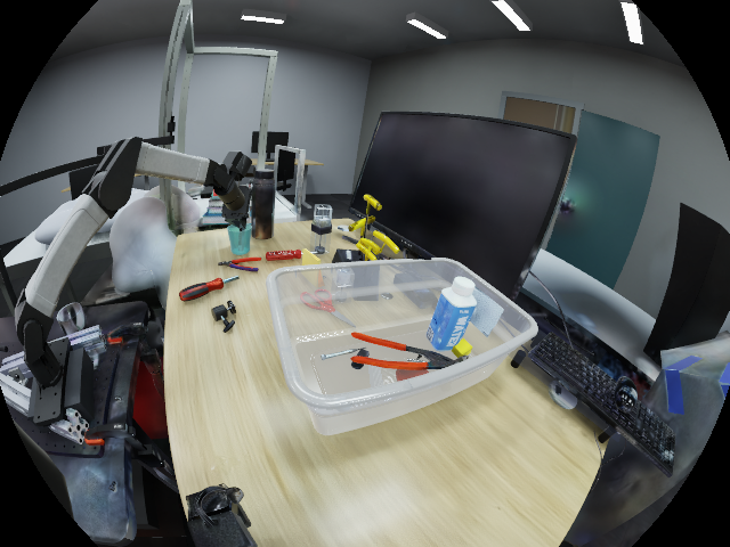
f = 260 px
Prompt: Taking 9 in as the threshold, is the spot at (335, 458) beyond it from the camera?
Response: yes

Prompt: Estimate the distance from the camera to the red handled pliers near (439, 362). Give it in inches.
Response: 17.4

Prompt: whats closer to the camera the clear container near (300, 321) or the spot at (168, 259)
Response: clear container near (300, 321)

Prompt: I want to know how far the clear container near (300, 321) is from the red handled pliers near (439, 362). Give it in inches.
Response: 10.3

Prompt: which one is more distant the spot at (144, 398) or the black keyboard near (597, 383)
Response: spot at (144, 398)

Prompt: Tell me how much more distant the spot at (508, 220) is than the spot at (284, 427). Give it in inches.
Response: 8.3

